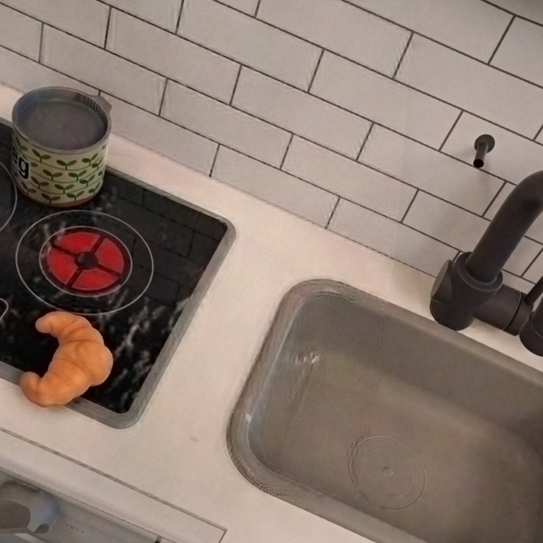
Query: Roughly how far is the gray stove knob at (37, 513) from the tap spout at (535, 332) in the actual scene, in cm? Digits only.
Result: 31.6
Query: Depth check: is pixel (274, 407) in front of the gray stove knob at (37, 513) from the camera's point of view?
Result: No
Query: The tap spout at (535, 332) is how far from the camera, in cm? Digits only.
Result: 48.5
Query: The bread at (71, 367) — depth, in cm? Digits only.
Result: 49.3
